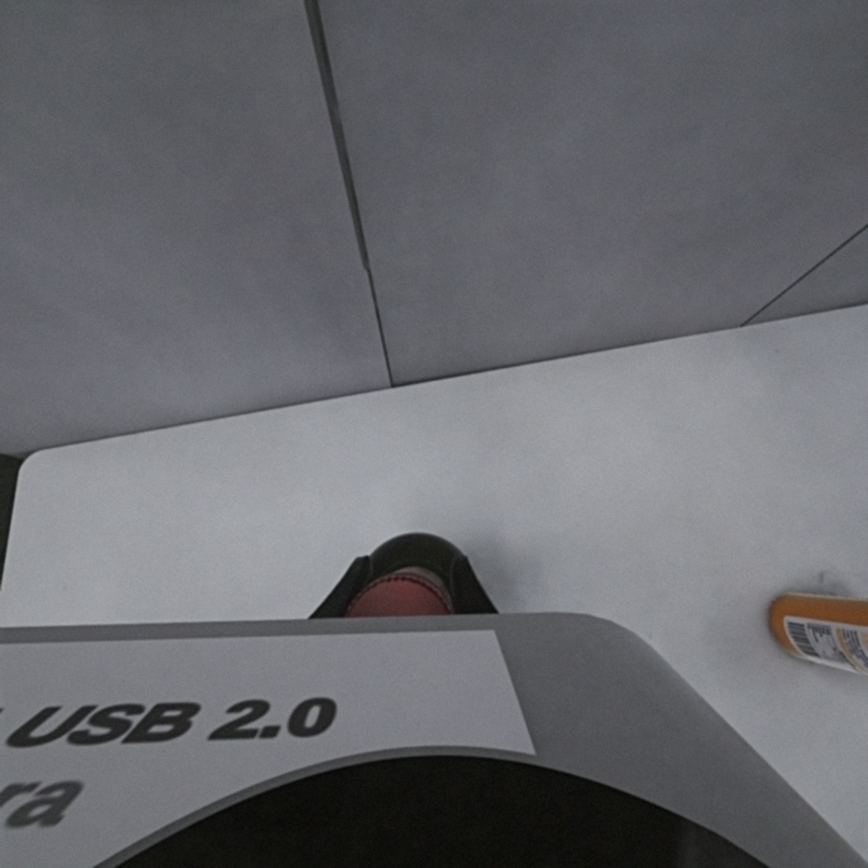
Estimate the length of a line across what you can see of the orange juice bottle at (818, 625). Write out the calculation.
True span ≈ 5.3 cm
Edges: (816, 661), (821, 595)
Apparent span = sqrt((821 - 816)^2 + (661 - 595)^2) = 66 px
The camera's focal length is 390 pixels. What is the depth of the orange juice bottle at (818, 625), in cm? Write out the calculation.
Depth = focal length * true span / apparent span = 390 * 5.3 / 66 = 31.3 cm
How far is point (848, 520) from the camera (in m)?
0.38
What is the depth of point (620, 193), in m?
0.24
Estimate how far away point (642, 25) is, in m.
0.16
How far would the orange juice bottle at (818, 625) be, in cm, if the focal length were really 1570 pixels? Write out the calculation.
Depth = focal length * true span / apparent span = 1570 * 5.3 / 66 = 126.1 cm
